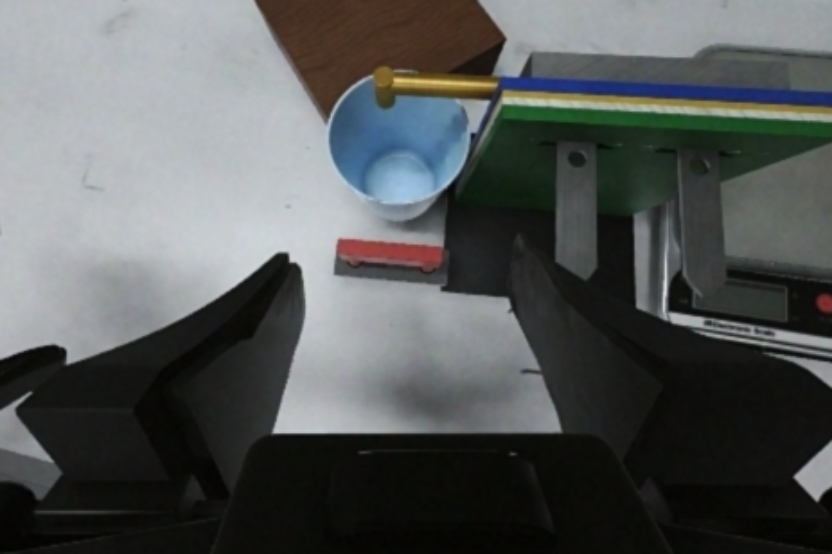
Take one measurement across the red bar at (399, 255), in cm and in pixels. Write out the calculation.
Real size ≈ 5.7 cm
Endpoints: (337, 251), (441, 259)
Size in the image = √((441 - 337)² + (259 - 251)²) = 104 px
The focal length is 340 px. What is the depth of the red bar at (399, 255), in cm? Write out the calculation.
Depth = focal length × real size / size in the image = 340 × 5.7 / 104 = 18.6 cm
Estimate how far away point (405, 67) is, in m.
0.229
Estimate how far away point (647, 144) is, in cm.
14.1
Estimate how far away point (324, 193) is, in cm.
26.4
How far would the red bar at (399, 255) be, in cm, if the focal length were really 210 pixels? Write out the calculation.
Depth = focal length × real size / size in the image = 210 × 5.7 / 104 = 11.5 cm
